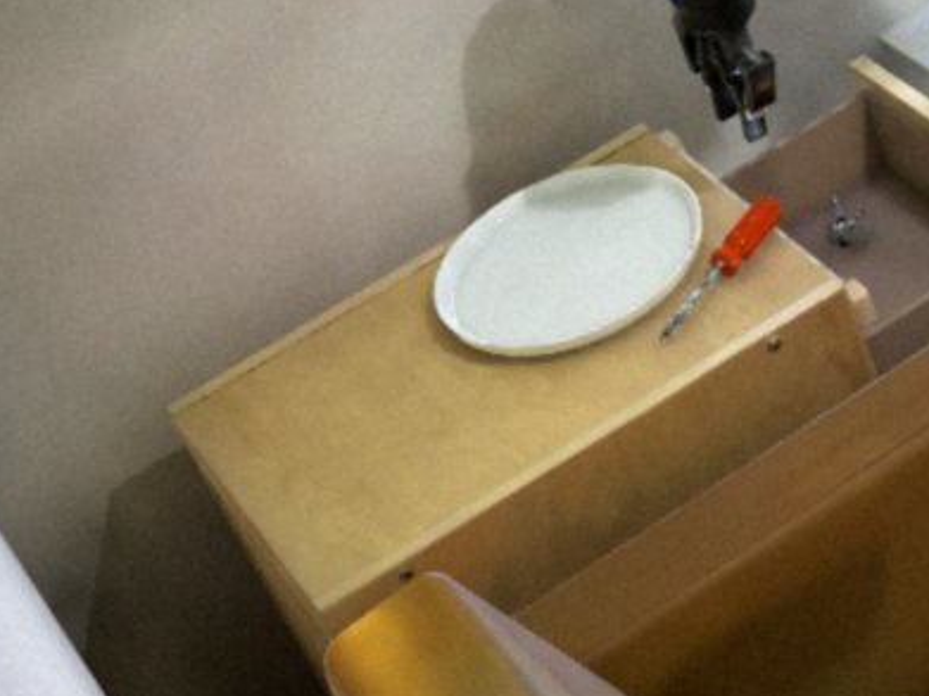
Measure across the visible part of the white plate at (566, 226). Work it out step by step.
Physical size ≈ 26.2 cm
Edges: (444, 323), (695, 197)
Size in pixels = √((695 - 444)² + (323 - 197)²) = 281 px
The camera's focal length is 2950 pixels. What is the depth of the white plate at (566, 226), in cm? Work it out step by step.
Depth = focal length · physical size / size in pixels = 2950 · 26.2 / 281 = 275.1 cm
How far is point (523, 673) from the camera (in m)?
2.173
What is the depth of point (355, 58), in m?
2.835
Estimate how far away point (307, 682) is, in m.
3.139
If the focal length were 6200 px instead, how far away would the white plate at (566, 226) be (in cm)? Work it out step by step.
Depth = focal length · physical size / size in pixels = 6200 · 26.2 / 281 = 578.1 cm
